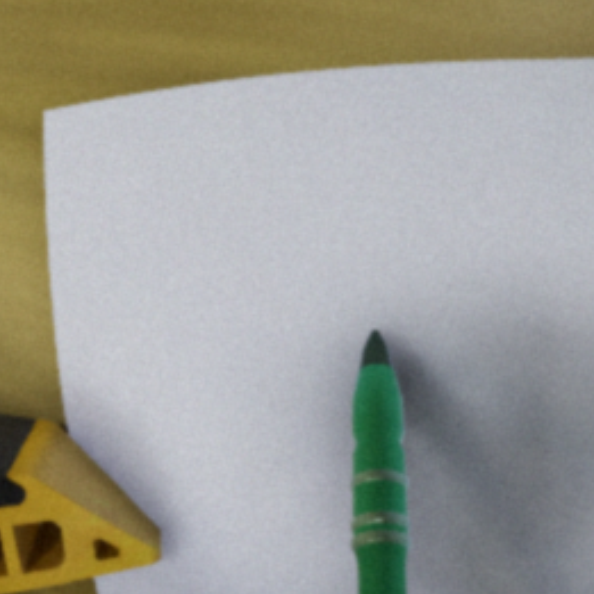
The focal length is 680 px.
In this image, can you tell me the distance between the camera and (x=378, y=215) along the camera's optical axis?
121 millimetres

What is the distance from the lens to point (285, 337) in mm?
131

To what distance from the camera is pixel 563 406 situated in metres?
0.113

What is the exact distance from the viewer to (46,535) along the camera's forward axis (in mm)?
140

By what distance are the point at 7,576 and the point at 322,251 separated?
0.298 feet

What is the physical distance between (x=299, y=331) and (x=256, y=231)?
0.069 feet

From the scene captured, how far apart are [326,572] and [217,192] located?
0.267 feet

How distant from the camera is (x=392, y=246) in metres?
0.121

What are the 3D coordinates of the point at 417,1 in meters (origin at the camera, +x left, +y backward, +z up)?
(-0.021, -0.115, 0.054)

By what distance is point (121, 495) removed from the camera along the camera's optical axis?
0.150 meters

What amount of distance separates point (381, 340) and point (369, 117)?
40mm

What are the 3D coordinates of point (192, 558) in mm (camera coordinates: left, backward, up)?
(25, -148, -60)

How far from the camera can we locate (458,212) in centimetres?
11.6

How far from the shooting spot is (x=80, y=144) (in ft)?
0.470

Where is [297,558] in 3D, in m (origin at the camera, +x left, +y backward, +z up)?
(0.001, -0.138, -0.056)

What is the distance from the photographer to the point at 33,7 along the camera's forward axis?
0.148 meters
